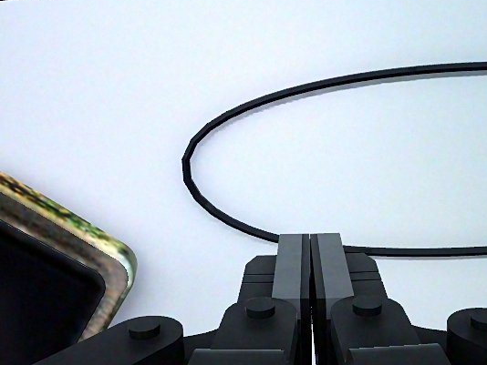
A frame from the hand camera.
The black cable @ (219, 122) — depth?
I'd estimate 252 mm.

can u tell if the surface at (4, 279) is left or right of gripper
Going by the photo, left.

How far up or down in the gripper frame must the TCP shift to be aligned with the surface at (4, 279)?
The up/down move of the end effector in its own frame that lines it up with the surface at (4, 279) is 41 mm down.

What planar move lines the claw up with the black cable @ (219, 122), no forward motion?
I'd say 31 mm to the left and 17 mm up.

